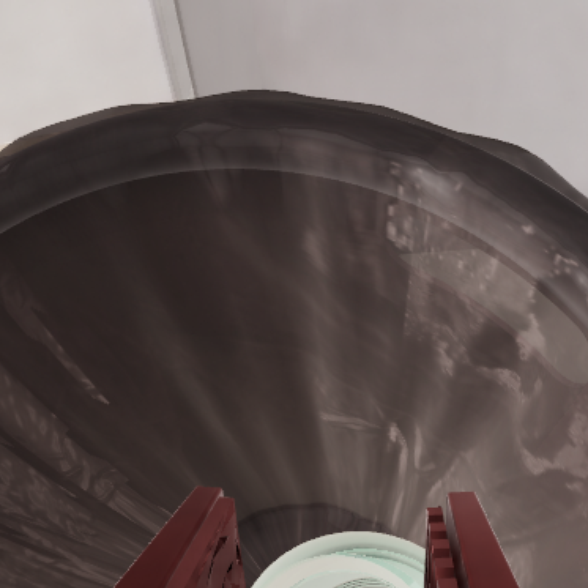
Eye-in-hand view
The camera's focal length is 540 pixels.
Query: What's the depth of the spot at pixel column 405, row 79 in this frame?
[1] 0.617 m
[2] 1.060 m
Result: 2
Query: Taking depth into account, what's the distance between the spot at pixel column 16, row 51 and the spot at pixel column 494, row 92?
[1] 0.970 m
[2] 0.634 m
Result: 1
Query: Roughly how much farther back than the spot at pixel column 130, row 71 is the spot at pixel column 560, row 166?
[1] 1.678 m
[2] 0.774 m
Result: 2
Query: What's the spatial distance between the spot at pixel column 312, row 11 and the spot at pixel column 405, row 79?
[1] 0.172 m
[2] 0.248 m
Result: 2
Query: How much extra depth does the spot at pixel column 494, row 92 have over the spot at pixel column 63, row 19?
[1] 0.681 m
[2] 1.540 m
[3] 1.024 m
[4] 2.315 m
Result: 1
Query: Range to the spot at pixel column 16, row 51?
[1] 0.681 m
[2] 0.394 m
Result: 2
